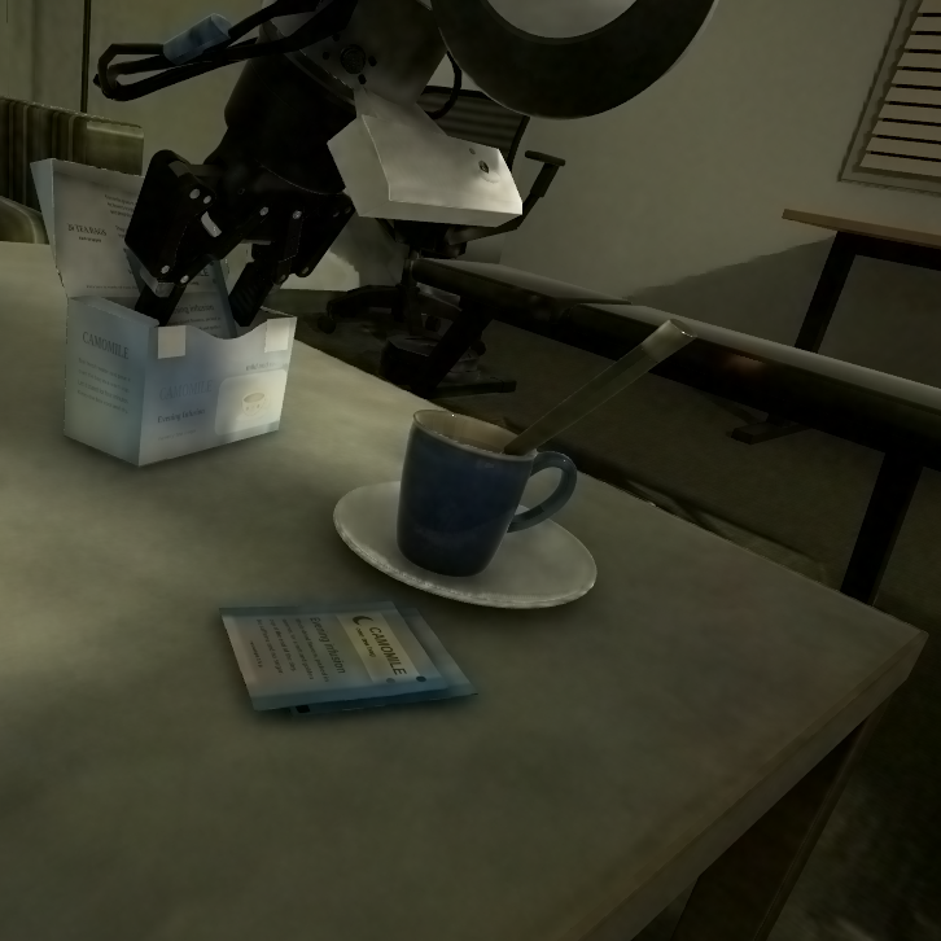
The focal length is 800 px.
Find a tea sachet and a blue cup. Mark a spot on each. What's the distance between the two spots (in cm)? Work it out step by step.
Tea sachet: at (342, 643), depth ~ 32.6 cm
Blue cup: at (449, 503), depth ~ 37.2 cm
Gap in the image plane ~ 7.4 cm
Depth gap = 37.2 - 32.6 = 4.6 cm
Straight-line distance = sqrt(gap in the image plane**2 + depth gap**2) = sqrt(7.4**2 + 4.6**2) = 8.7 cm
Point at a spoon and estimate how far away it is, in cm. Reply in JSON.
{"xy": [650, 353], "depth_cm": 31.8}
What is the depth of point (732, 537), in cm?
184.9
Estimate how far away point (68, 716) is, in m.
0.270
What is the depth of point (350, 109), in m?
0.386
